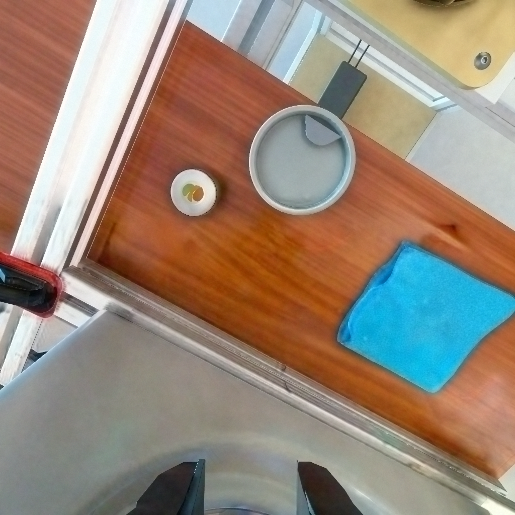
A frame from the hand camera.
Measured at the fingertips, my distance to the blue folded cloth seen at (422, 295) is 21 cm.
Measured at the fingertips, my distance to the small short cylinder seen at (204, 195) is 18 cm.
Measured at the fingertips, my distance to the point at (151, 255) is 20 cm.
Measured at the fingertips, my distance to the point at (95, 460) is 8 cm.
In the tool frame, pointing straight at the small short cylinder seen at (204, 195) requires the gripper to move up.
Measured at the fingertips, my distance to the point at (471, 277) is 23 cm.
